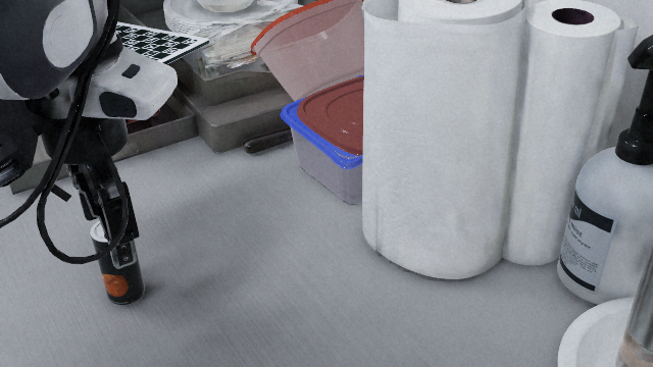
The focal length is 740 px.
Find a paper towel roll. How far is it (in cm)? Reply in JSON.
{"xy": [441, 89], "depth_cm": 69.0}
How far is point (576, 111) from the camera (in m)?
0.715
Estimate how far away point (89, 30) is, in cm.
55.7
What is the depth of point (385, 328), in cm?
75.6
